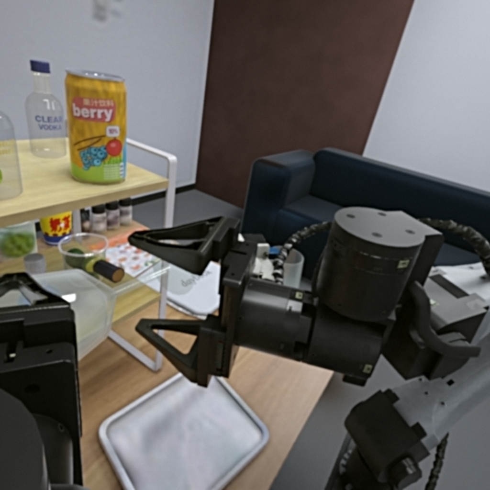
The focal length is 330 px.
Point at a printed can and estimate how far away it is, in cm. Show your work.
Pixel: (93, 101)
Edge pixels: (95, 71), (95, 184)
Apparent size = 184 - 71 = 113 px
True size ~ 10.9 cm
Distance from the camera = focal length * true size / apparent size = 330 * 10.9 / 113 = 31.8 cm
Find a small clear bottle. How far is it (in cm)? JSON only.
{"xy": [38, 105], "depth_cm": 36.8}
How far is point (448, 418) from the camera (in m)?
0.372
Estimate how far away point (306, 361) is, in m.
0.251
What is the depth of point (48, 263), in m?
0.504
